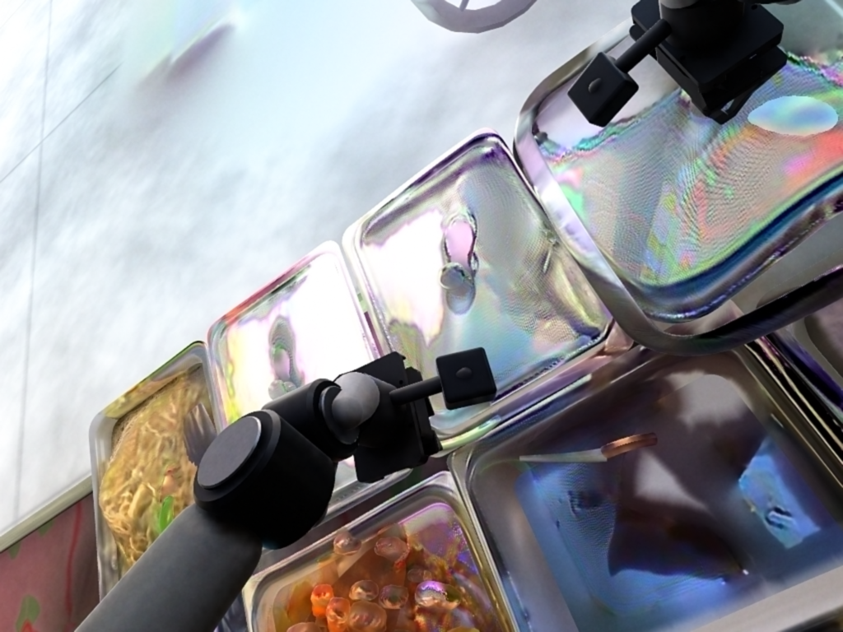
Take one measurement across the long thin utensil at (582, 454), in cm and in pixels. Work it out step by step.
Physical span ~ 11.5 cm
Opposite edges: (542, 462), (657, 441)
Apparent span = sqrt((657 - 542)**2 + (462 - 441)**2) = 117 px
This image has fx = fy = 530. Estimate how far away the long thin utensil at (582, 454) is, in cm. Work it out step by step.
Distance = focal length * physical span / apparent span = 530 * 11.5 / 117 = 52.1 cm
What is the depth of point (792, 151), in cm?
46.5
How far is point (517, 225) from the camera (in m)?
0.612
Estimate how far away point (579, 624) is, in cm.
51.7
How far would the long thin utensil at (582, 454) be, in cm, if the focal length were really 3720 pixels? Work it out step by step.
Distance = focal length * physical span / apparent span = 3720 * 11.5 / 117 = 365.6 cm
